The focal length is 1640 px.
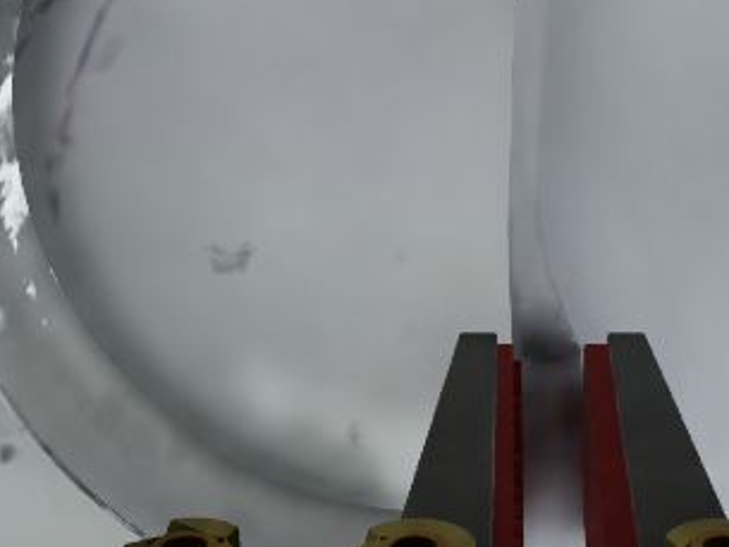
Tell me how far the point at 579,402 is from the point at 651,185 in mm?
68

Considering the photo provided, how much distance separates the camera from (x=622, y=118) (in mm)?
260

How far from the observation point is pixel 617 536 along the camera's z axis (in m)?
0.155

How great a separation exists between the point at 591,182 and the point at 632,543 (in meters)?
0.109

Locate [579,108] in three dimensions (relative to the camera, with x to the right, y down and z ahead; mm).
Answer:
(34, -26, 255)

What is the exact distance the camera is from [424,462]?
0.169 metres

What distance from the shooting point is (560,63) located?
0.832 feet

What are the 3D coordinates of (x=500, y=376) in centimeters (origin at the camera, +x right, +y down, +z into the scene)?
(1.6, 1.2, 19.3)

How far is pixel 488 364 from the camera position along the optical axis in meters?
0.194

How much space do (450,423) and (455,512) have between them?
2.1cm

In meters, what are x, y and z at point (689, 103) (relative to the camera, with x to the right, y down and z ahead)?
(0.054, -0.028, 0.269)

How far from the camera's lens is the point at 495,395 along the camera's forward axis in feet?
0.615

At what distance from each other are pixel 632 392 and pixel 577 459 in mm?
20

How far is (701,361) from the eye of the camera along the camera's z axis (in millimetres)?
263

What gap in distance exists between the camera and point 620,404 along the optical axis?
182 mm

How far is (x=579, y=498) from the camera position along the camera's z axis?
0.662 feet
